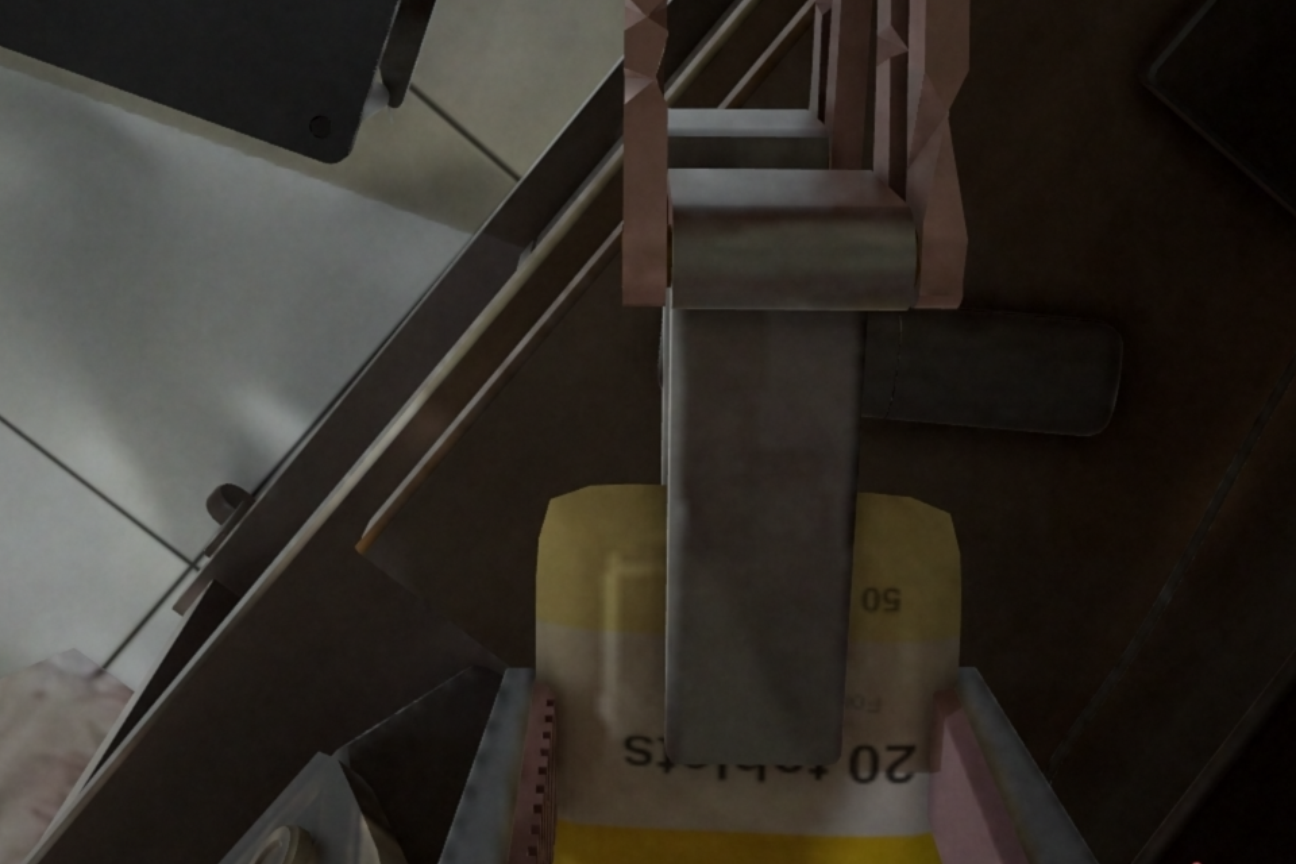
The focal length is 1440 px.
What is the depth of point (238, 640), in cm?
60.7
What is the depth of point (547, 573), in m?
0.192
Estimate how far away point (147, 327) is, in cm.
116.1
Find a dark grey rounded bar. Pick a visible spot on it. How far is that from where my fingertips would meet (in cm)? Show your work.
Where the fingertips would meet: pixel (739, 726), depth ~ 20.3 cm
Dark grey rounded bar: pixel (1063, 389), depth ~ 42.8 cm
Ahead = object depth - fingertip depth = 42.8 - 20.3 = 22.5 cm
Right of the fingertips ~ 11.1 cm
Down from the fingertips ~ -3.4 cm
Total distance = sqrt(ahead**2 + right**2 + down**2) = sqrt(22.5**2 + 11.1**2 + (-3.4)**2) = 25.3 cm
